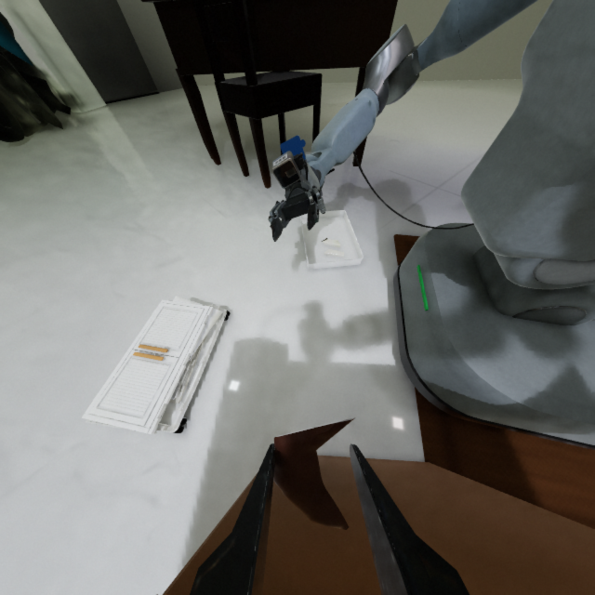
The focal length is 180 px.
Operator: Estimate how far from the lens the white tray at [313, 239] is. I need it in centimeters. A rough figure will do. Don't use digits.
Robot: Ninety-six centimetres.
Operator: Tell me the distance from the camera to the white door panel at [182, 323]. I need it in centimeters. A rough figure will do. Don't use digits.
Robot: Fifty-nine centimetres.
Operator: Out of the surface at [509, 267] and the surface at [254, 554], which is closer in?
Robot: The surface at [254, 554].
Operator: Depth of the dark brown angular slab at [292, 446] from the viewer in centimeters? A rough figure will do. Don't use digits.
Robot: Seven centimetres.
